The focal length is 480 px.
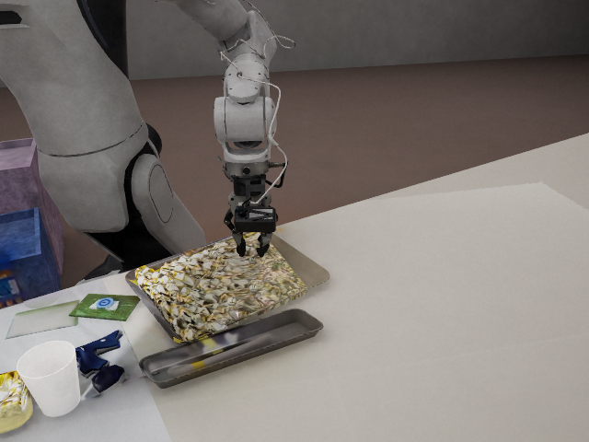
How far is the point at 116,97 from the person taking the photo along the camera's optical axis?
37.58 inches

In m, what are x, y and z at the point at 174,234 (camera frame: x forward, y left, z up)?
(1.236, 0.307, -0.034)

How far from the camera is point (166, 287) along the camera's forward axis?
84.5 cm

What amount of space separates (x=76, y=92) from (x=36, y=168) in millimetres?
1403

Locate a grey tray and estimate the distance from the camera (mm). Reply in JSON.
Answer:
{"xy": [179, 363], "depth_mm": 715}

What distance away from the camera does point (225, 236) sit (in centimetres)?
253.4

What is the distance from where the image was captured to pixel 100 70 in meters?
0.900

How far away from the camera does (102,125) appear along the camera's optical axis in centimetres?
95.4

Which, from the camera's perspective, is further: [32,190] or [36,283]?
[32,190]

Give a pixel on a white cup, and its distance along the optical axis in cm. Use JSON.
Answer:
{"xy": [56, 376], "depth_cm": 59.9}

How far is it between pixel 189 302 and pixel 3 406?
0.943 feet

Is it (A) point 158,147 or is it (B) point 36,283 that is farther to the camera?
(B) point 36,283

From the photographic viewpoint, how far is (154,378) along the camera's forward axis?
2.252 ft

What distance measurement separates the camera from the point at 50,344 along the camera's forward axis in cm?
64.7

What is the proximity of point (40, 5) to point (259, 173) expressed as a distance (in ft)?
1.434

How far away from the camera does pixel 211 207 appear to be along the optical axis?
111.79 inches

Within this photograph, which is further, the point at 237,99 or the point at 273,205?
the point at 273,205

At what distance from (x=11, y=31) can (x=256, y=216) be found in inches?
20.33

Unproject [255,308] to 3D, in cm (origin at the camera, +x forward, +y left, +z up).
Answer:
(80.5, 6.5, -14.5)
